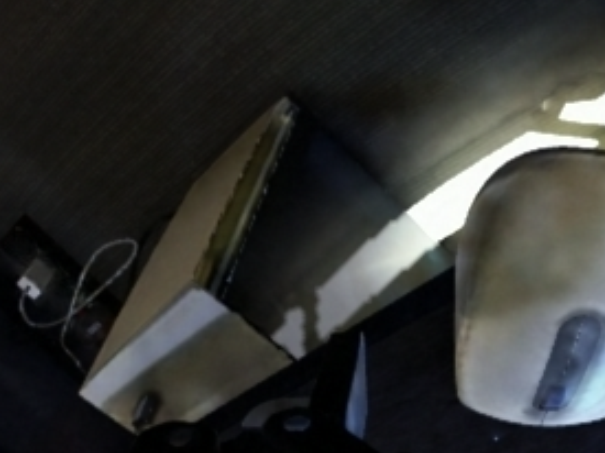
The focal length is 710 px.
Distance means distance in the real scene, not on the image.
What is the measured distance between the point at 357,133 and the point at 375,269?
23.6 centimetres

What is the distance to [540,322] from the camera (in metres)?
0.161

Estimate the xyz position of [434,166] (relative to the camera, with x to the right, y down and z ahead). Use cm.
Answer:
(18.2, -8.5, 97.6)

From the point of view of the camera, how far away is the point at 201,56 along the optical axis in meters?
0.948

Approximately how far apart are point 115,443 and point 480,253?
4.053ft

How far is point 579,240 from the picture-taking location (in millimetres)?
152

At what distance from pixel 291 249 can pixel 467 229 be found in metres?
0.537

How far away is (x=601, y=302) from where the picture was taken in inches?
6.12

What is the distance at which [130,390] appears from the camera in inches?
25.64

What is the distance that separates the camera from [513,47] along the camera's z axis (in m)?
0.867

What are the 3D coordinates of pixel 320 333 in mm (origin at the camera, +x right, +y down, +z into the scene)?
(16, 98, 652)

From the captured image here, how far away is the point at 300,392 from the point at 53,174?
95.3 centimetres

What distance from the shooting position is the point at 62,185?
43.18 inches

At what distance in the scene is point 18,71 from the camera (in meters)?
1.002

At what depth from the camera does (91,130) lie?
1036mm

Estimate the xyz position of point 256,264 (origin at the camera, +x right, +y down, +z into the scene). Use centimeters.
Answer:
(-4.2, 3.4, 64.4)

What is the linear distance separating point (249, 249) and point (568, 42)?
0.504 meters
